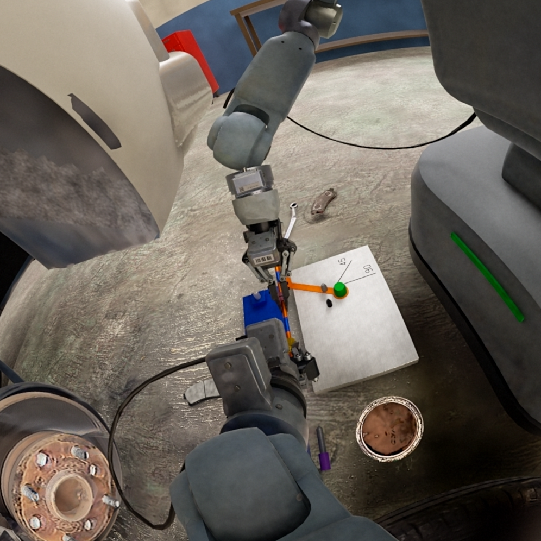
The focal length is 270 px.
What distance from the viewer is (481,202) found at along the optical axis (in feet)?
0.937

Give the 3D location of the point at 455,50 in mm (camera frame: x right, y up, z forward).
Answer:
(147, 173, 130)

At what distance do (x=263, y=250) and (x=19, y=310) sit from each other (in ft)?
6.411

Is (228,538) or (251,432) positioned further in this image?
(251,432)

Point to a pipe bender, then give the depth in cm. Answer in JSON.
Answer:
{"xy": [347, 293], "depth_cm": 56.3}

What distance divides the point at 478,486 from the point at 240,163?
1.891 ft

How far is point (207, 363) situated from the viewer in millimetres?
206

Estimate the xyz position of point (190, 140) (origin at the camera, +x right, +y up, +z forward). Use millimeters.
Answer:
(-189, 309, 583)

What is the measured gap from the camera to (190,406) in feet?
1.760

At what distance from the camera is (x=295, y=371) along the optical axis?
284 mm

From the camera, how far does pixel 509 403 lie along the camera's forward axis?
26.0cm

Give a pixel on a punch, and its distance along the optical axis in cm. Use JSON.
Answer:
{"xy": [323, 463], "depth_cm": 37.3}

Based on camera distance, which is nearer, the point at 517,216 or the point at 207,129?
the point at 517,216

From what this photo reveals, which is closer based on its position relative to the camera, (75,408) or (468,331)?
(75,408)

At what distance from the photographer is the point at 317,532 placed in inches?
3.38

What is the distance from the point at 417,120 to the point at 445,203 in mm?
951

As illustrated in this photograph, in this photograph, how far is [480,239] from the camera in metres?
0.276

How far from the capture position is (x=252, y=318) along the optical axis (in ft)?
2.005

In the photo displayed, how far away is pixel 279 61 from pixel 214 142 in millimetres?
183
